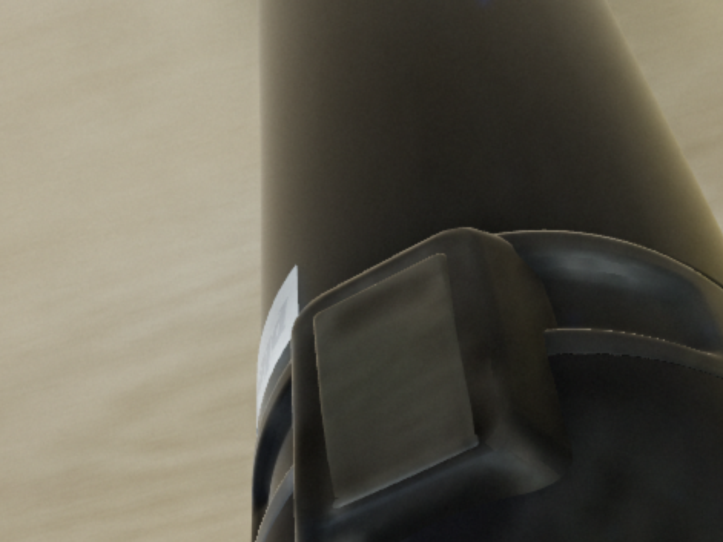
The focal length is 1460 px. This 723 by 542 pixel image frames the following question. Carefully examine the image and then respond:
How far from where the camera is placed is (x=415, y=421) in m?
0.129

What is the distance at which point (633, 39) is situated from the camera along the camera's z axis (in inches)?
13.24

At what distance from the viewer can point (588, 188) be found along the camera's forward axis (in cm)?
16.6

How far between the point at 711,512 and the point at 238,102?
0.763 feet

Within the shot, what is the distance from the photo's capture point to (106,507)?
40.5cm

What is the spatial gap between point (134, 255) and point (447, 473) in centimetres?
24.7

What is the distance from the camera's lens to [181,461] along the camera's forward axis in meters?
0.397

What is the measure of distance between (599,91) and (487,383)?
0.245ft

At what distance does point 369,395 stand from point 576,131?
0.058m

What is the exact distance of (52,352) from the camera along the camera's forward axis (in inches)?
14.78

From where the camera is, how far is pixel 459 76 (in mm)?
190

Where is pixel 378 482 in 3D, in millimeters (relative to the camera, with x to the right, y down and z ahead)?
(1, 18, 126)

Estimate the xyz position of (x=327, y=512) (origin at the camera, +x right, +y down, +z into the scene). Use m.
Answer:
(-0.003, 0.021, 0.126)

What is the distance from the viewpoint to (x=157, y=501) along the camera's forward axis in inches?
15.94

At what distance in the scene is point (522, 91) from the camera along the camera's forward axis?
18.5 centimetres

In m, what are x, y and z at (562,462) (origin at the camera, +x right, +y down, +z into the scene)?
(0.017, 0.016, 0.124)
